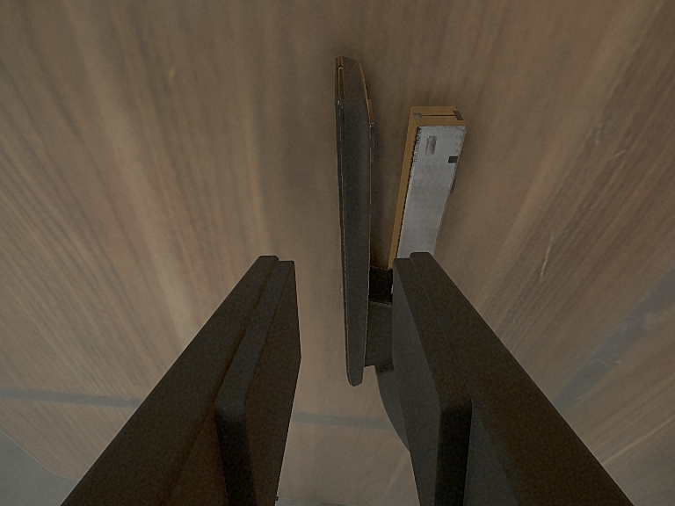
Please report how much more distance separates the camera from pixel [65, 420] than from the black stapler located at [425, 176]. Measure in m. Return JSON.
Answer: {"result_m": 0.227}
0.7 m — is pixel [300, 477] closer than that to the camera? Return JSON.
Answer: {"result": true}
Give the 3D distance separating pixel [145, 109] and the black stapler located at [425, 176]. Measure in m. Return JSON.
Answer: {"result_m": 0.109}
